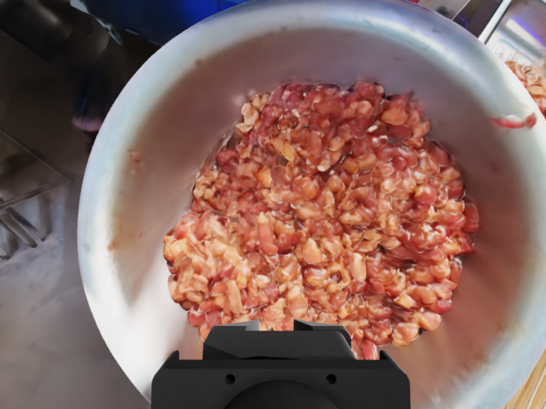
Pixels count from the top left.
Relative to my fingertips, how far to the side is the pink orange meat chunk at column 298, row 300? Use mm.

Right by 28 mm.

What is the lateral distance, with direction, from the gripper tips to the spot at pixel column 495, row 277? Use mm.

Right by 240 mm.

tool tip to the spot at pixel column 404, row 333, distance please
Use mm.

191 mm.

Distance between end-effector fingertips and the spot at pixel column 355, row 159? Use mm.

200 mm.

Forward distance along the gripper's axis, fingertips to the pink orange meat chunk at column 298, row 300? Use mm.

80 mm.

Please tell me how far I should go up or down in the gripper's own frame to center on the spot at pixel column 495, row 277. Use mm.

Up by 25 mm.

Quick check: fingertips to the spot at pixel column 495, row 277, along the approach axis, how far? Use mm.

57 mm.

